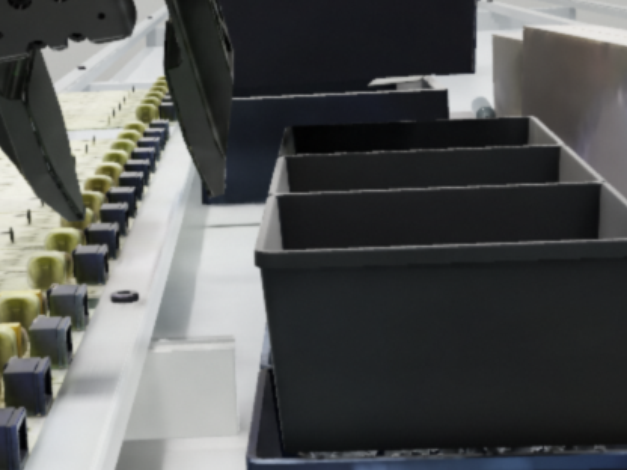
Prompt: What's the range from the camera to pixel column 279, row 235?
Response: 609 millimeters

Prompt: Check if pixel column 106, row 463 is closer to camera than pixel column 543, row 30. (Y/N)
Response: Y

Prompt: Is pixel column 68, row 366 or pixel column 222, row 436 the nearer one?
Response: Pixel column 68, row 366

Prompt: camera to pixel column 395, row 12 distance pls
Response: 704 millimeters

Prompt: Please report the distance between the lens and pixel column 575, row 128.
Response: 1450 millimeters

